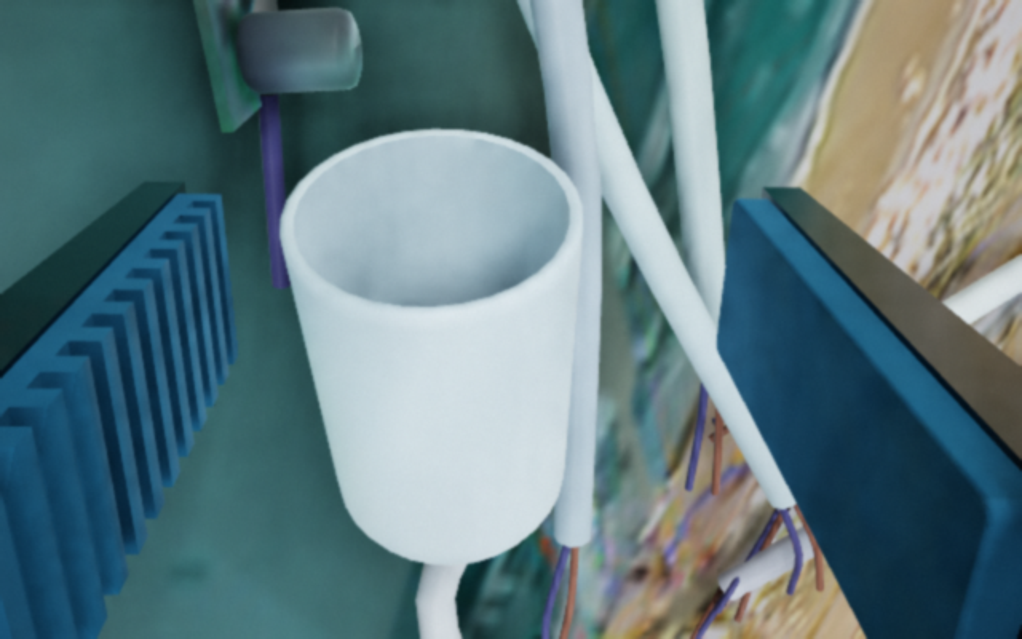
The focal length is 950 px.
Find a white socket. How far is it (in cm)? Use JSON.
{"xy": [415, 374], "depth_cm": 8.4}
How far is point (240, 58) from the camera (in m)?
0.087
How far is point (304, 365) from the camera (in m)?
0.118
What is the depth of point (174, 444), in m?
0.072
